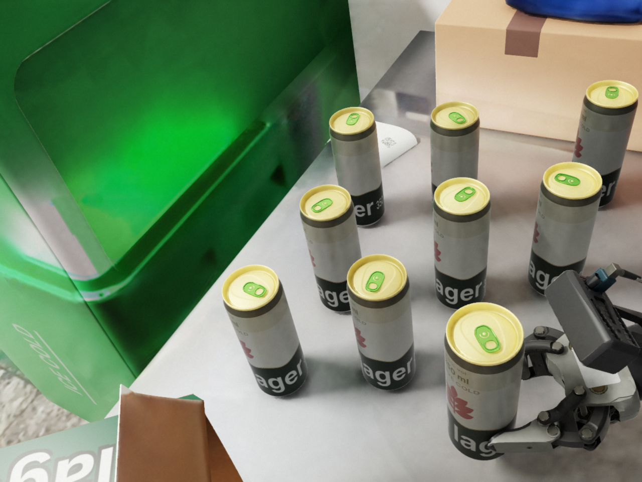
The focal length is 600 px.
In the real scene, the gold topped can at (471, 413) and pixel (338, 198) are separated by 26 cm, point to point.
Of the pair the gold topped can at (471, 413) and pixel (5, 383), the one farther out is pixel (5, 383).
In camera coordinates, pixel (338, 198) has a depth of 62 cm.
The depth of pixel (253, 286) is 55 cm.
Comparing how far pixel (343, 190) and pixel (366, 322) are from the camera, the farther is pixel (343, 190).
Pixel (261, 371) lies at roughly 60 cm from the camera.
